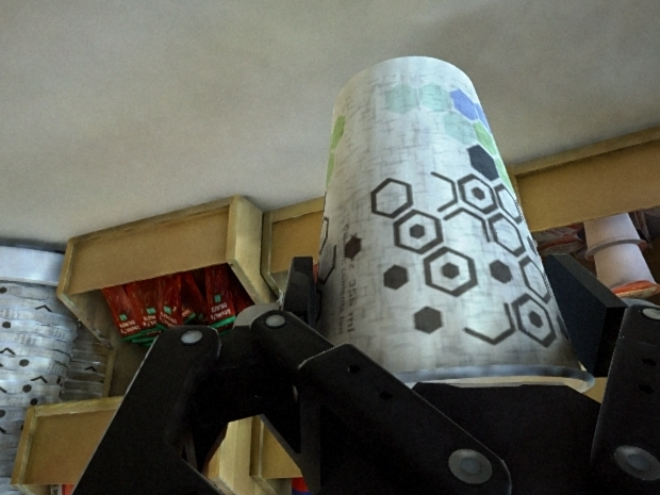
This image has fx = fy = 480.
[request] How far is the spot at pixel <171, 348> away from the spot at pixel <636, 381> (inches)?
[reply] 3.6 in
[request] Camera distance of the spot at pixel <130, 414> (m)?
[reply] 0.088 m
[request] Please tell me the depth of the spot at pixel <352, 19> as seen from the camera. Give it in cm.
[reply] 21.1 cm
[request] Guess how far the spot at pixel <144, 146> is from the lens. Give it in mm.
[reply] 296 mm
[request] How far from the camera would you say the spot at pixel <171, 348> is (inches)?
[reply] 4.2 in
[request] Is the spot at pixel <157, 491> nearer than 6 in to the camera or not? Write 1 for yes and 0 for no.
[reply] 1
